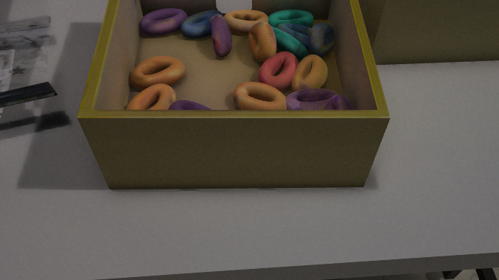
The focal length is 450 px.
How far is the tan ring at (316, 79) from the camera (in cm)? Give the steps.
Actual size ≈ 1.8 cm
Edge pixels: (294, 74), (327, 69)
Size in the image = √((327 − 294)² + (74 − 69)²) = 33 px
Distance from the camera = focal length × actual size / size in the image = 450 × 1.8 / 33 = 24.5 cm
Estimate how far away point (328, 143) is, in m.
0.183
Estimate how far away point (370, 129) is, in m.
0.177
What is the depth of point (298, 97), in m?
0.220
